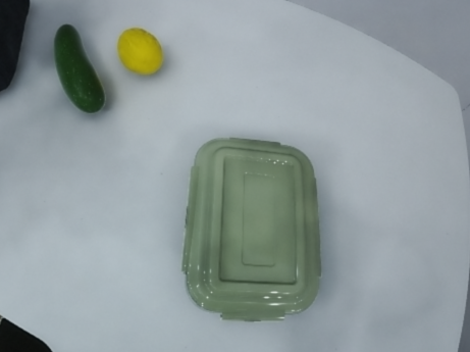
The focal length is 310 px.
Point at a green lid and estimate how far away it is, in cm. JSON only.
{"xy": [268, 214], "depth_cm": 22.8}
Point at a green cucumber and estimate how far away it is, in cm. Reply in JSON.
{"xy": [74, 54], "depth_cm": 28.0}
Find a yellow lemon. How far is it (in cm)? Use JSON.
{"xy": [149, 58], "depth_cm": 29.5}
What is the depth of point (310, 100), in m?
0.34
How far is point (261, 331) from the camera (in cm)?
25.8
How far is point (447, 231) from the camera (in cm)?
30.7
